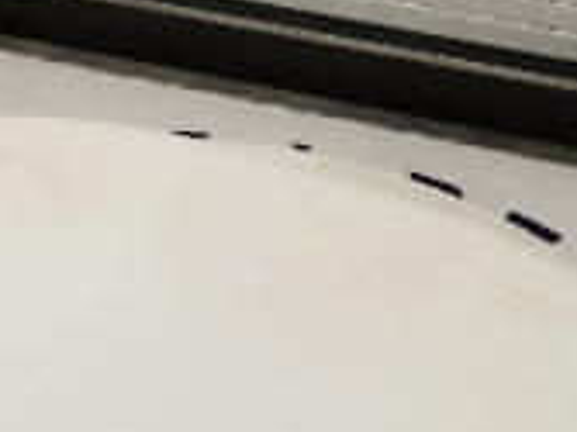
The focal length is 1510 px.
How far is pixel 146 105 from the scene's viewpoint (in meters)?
0.181

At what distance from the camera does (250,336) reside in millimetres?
110

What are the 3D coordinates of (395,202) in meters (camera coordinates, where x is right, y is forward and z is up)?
(0.008, 0.123, 0.001)

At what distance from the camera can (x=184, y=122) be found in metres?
0.180

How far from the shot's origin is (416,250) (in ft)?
0.391

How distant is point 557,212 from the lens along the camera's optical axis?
0.176 meters

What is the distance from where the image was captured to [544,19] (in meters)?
0.170

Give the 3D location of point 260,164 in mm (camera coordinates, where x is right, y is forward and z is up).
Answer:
(-2, 123, 4)

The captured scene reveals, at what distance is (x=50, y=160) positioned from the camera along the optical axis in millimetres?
120

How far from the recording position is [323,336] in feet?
0.367

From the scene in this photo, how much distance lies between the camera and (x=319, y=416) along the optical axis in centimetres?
10.7
